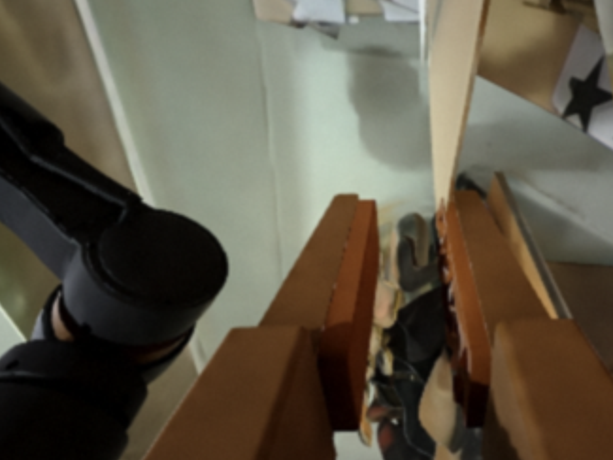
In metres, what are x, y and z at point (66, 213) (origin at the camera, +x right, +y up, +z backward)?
(-0.128, 0.011, -0.269)

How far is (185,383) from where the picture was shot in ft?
3.924

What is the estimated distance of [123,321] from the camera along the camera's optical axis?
0.848 feet

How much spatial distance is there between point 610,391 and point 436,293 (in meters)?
0.595

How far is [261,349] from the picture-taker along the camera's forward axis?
32 mm

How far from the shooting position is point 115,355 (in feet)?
0.934

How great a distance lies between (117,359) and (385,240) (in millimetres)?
500

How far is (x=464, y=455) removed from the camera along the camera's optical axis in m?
0.559

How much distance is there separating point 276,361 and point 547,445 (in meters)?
0.020

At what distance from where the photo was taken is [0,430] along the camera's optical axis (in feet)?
0.752

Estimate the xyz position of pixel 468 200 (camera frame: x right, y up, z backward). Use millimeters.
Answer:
(28, 5, -55)

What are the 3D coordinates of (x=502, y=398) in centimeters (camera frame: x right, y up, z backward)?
(1.7, -1.4, -2.7)

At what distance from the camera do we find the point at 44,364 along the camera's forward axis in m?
0.261

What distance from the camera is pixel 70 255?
267 mm

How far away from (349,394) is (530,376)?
0.062ft

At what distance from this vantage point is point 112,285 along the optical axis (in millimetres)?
249
